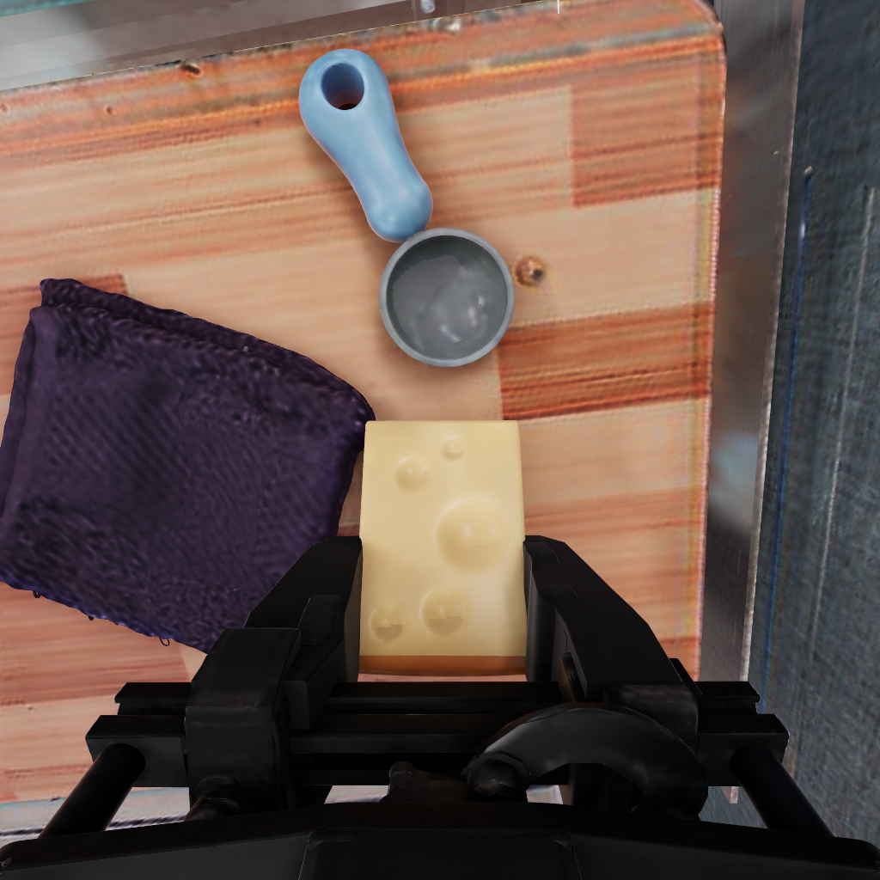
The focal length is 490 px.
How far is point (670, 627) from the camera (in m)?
0.18
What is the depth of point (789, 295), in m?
0.21
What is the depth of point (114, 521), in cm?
15.3
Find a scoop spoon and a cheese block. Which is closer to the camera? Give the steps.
Scoop spoon: at (455, 275), depth ≈ 14.2 cm
Cheese block: at (452, 522), depth ≈ 11.3 cm
Compare the depths: 11.3 < 14.2
Answer: cheese block
